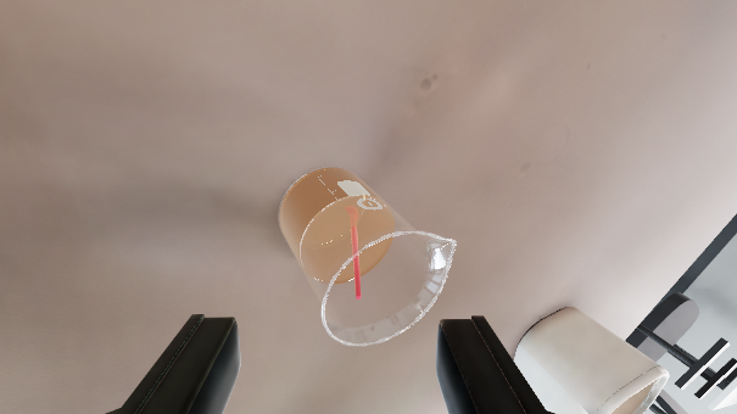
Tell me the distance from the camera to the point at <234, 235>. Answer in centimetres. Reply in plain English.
In camera coordinates, the point at <234, 235> has a depth of 25.5 centimetres.
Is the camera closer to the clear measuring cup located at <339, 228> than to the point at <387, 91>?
yes
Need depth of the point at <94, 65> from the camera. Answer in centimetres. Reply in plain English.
From the viewpoint of this photo, the point at <94, 65> is 17.7 centimetres away.
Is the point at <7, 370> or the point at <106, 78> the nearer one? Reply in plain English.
Of the point at <7, 370> and the point at <106, 78>, the lower depth value goes to the point at <106, 78>.
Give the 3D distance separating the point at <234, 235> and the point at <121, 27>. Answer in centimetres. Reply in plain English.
The point at <234, 235> and the point at <121, 27> sit about 13.4 centimetres from each other.
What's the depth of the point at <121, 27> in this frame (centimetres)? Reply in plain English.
The distance from the camera to the point at <121, 27> is 17.6 centimetres.
